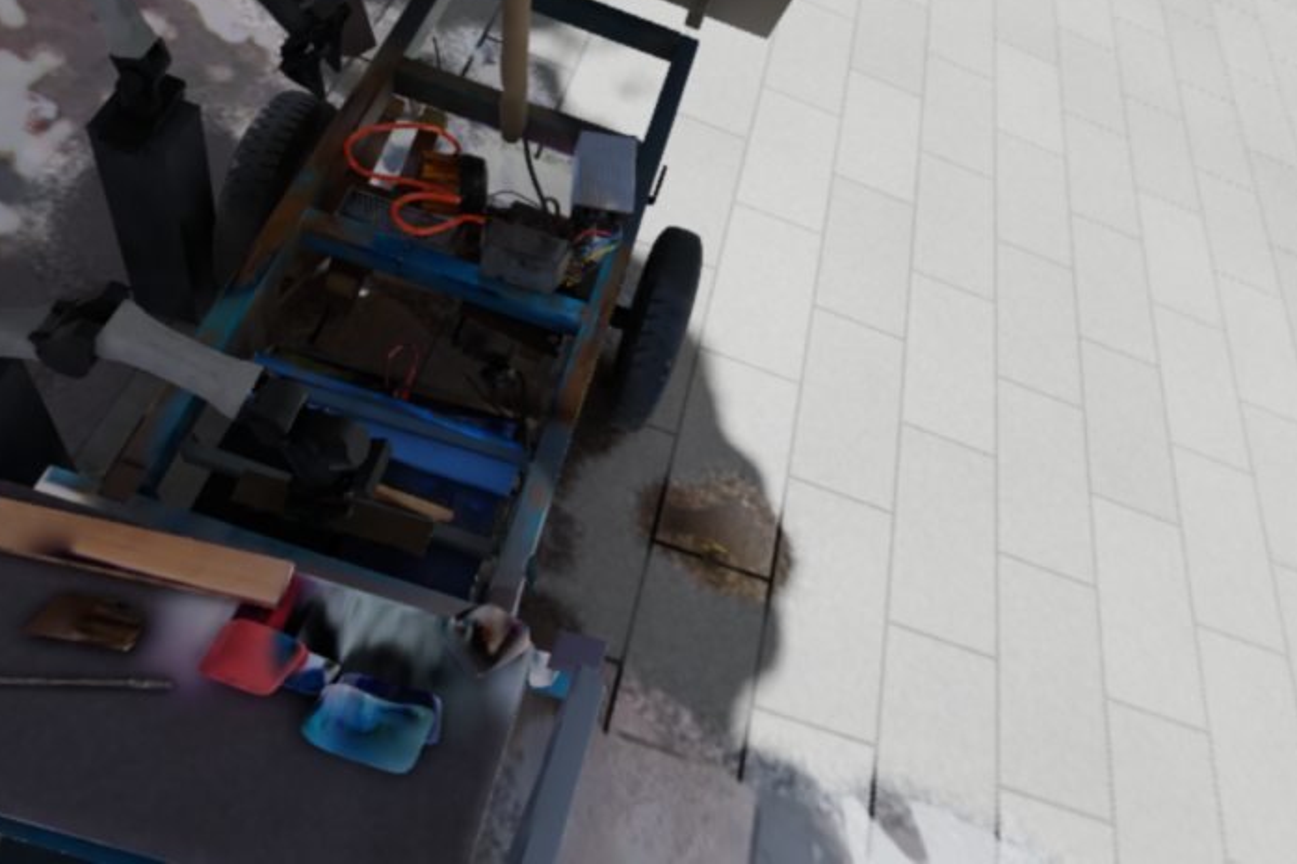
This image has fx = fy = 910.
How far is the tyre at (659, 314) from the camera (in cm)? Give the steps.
Physical span ≈ 46.1 cm
Opposite edges: (624, 431), (686, 228)
Span in pixels = √((686 - 624)² + (431 - 228)²) = 212 px
Distance from the camera = focal length × physical span / span in pixels = 910 × 46.1 / 212 = 197.9 cm
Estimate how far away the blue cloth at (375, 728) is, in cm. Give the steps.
Physical span ≈ 14.0 cm
Opposite edges: (312, 707), (423, 744)
Span in pixels = √((423 - 312)² + (744 - 707)²) = 117 px
Distance from the camera = focal length × physical span / span in pixels = 910 × 14.0 / 117 = 108.9 cm
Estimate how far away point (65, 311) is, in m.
1.154
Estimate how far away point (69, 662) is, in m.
1.082
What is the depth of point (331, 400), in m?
1.572
